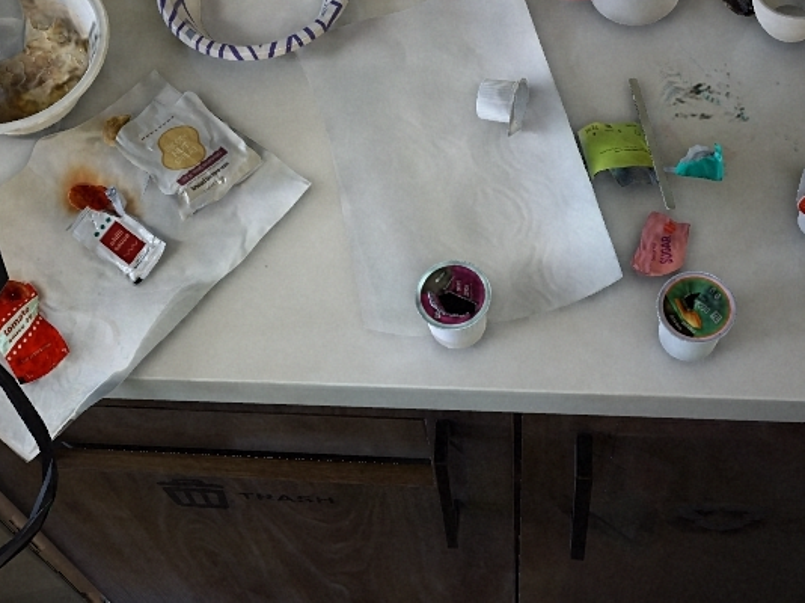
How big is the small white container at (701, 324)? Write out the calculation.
Real span ≈ 6.0 cm
Edges: (697, 271), (697, 360)
Span in the image = 360 − 271 = 89 px
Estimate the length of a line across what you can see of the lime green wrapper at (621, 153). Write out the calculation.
Real span ≈ 4.5 cm
Edges: (586, 164), (648, 146)
Span in the image = √((648 − 586)² + (164 − 146)²) = 65 px
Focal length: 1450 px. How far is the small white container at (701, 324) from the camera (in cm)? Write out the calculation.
Depth = focal length × real span ÷ span in the image = 1450 × 6.0 ÷ 89 = 97.8 cm
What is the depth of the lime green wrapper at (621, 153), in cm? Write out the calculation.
Depth = focal length × real span ÷ span in the image = 1450 × 4.5 ÷ 65 = 100.4 cm
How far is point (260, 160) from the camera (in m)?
1.065
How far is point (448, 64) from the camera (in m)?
1.089
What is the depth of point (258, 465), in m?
1.226
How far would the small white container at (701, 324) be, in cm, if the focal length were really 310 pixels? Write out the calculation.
Depth = focal length × real span ÷ span in the image = 310 × 6.0 ÷ 89 = 20.9 cm
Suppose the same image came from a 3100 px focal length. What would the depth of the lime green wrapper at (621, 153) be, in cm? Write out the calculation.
Depth = focal length × real span ÷ span in the image = 3100 × 4.5 ÷ 65 = 214.6 cm
